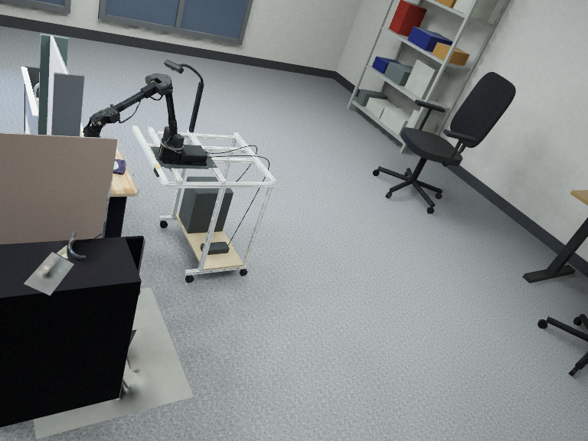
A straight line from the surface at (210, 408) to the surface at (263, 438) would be 0.2 metres long.
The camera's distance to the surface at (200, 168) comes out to 2.0 metres.
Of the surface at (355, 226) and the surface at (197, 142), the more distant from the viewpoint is the surface at (355, 226).
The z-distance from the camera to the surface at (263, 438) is 1.8 metres.
